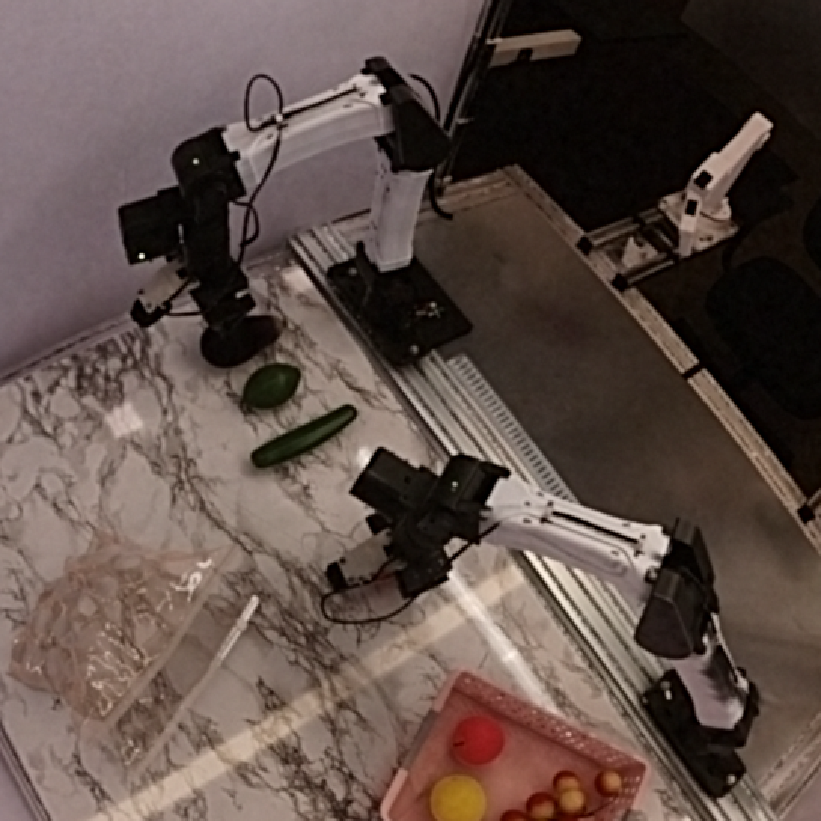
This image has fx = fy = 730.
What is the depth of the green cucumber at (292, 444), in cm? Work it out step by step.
Physical size ≈ 16.6 cm
Opposite edges: (253, 464), (356, 412)
Apparent size = √((356 − 253)² + (464 − 412)²) = 115 px
Depth = focal length × physical size ÷ apparent size = 730 × 16.6 ÷ 115 = 105.4 cm
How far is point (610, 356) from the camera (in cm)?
122.5
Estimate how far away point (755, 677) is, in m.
1.021
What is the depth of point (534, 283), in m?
1.259
